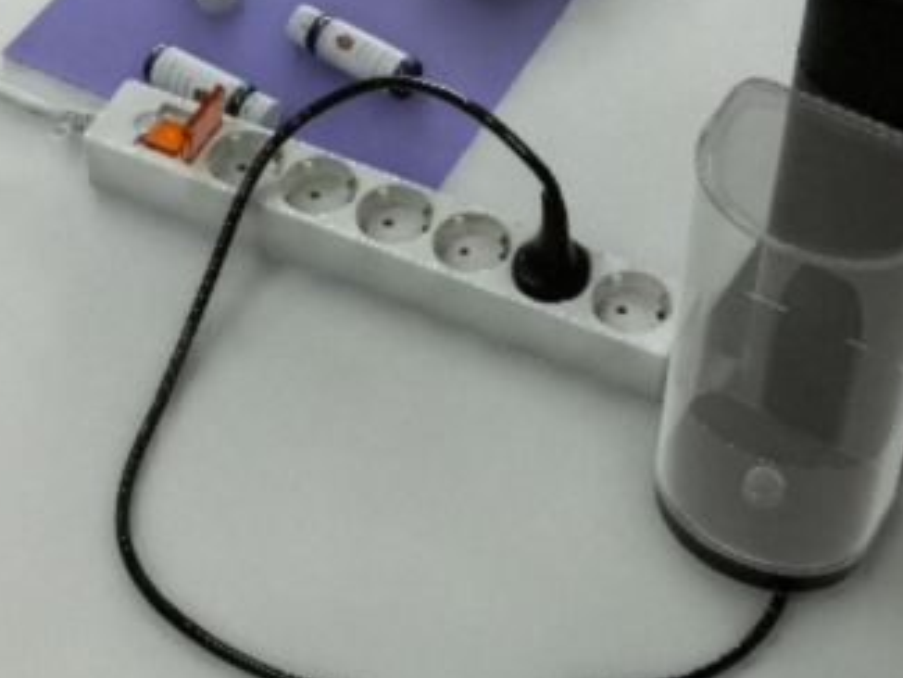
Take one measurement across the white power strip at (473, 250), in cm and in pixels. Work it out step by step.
Actual span ≈ 5.8 cm
Endpoints: (447, 321), (489, 211)
Apparent span = √((489 - 447)² + (321 - 211)²) = 118 px
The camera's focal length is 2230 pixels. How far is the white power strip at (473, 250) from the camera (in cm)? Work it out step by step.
Depth = focal length · actual span / apparent span = 2230 · 5.8 / 118 = 109.6 cm
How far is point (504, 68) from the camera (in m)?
1.226
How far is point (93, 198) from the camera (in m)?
1.157
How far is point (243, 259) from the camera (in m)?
1.129
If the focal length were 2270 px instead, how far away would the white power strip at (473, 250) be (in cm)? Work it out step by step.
Depth = focal length · actual span / apparent span = 2270 · 5.8 / 118 = 111.6 cm
